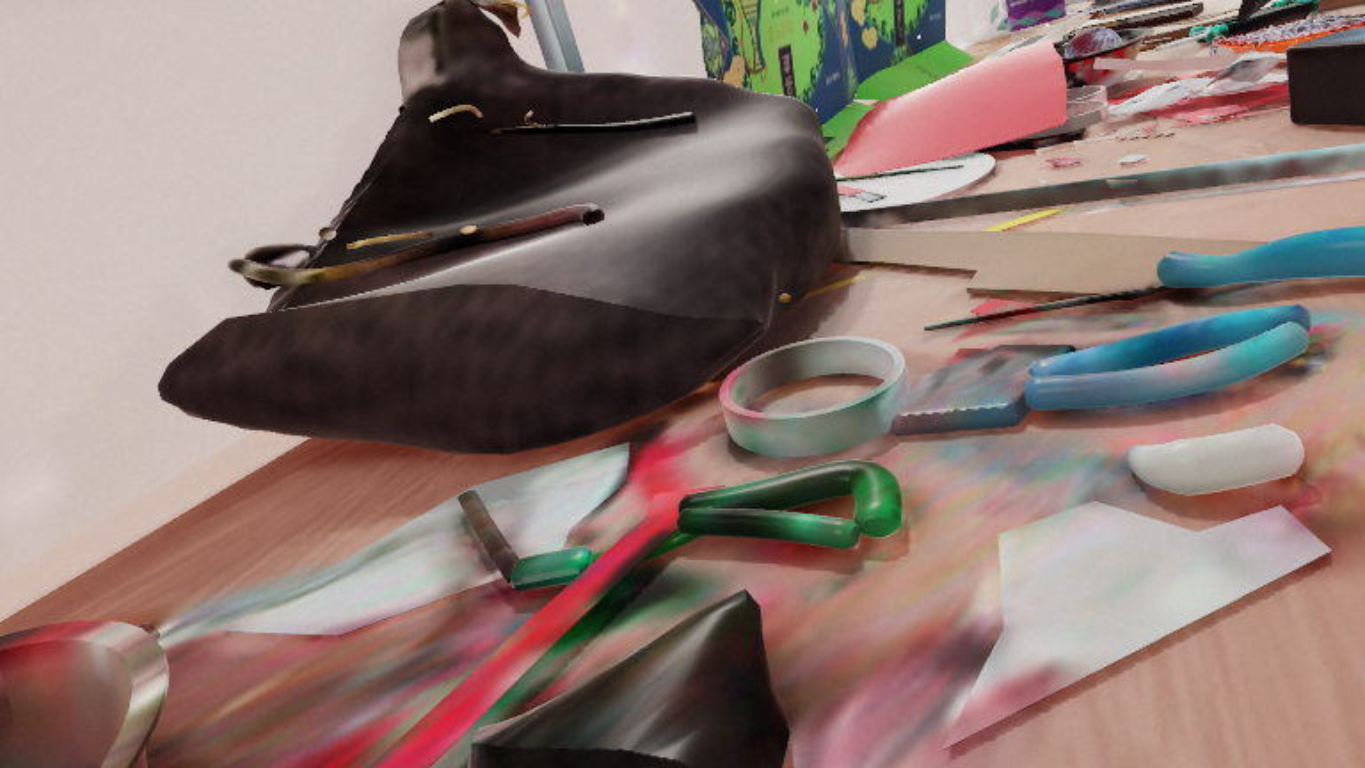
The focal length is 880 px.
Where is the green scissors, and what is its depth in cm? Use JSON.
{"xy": [754, 514], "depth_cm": 28.3}
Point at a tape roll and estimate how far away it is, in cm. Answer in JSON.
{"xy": [777, 363], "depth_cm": 39.9}
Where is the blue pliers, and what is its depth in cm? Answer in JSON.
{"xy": [1097, 376], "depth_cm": 30.5}
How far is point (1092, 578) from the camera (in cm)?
22.8
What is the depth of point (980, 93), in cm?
81.9
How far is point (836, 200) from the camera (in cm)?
54.1
